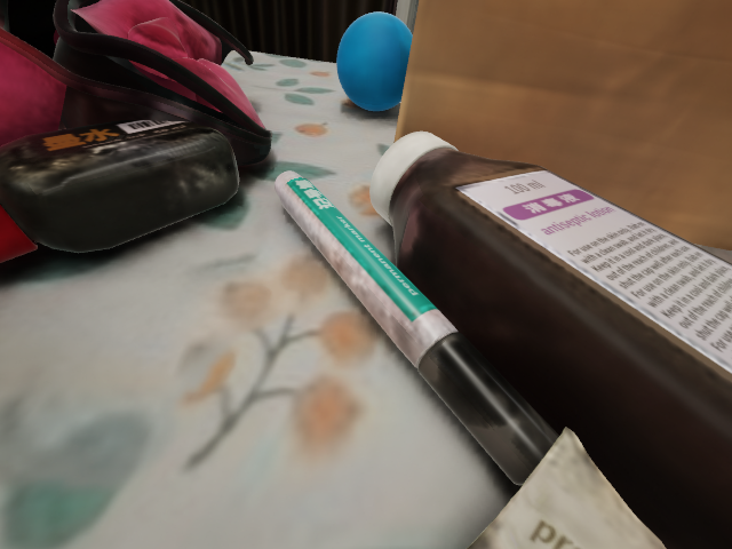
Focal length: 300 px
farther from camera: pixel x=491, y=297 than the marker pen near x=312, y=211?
no
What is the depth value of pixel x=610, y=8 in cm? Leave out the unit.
10.7
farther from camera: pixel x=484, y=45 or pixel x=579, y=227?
pixel x=484, y=45
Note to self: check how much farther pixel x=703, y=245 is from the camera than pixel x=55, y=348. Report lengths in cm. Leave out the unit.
7.2
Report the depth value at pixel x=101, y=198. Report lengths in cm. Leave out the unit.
9.6
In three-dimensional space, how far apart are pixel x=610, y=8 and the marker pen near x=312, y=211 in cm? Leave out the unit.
12.7
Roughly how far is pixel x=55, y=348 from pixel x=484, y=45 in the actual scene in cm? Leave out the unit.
17.7
